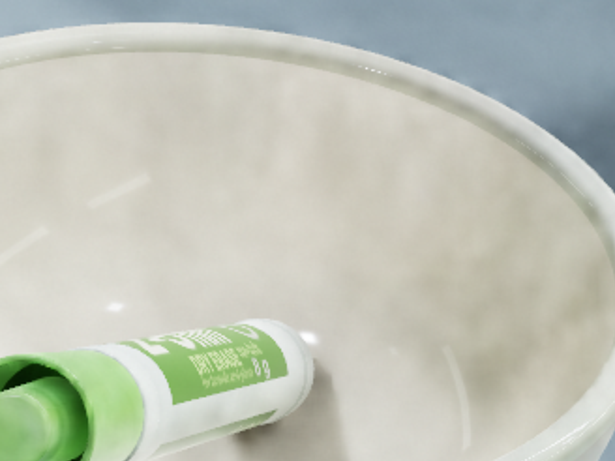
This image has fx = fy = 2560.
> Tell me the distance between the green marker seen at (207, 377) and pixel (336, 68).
roughly 8.0 centimetres
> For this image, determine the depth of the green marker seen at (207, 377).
roughly 35.7 centimetres
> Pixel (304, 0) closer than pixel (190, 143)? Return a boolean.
false
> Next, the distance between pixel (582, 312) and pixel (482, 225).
roughly 3.1 centimetres
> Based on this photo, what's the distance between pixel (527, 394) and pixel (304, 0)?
roughly 16.7 centimetres
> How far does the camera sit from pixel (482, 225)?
roughly 41.1 centimetres
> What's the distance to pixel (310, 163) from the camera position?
roughly 42.6 centimetres
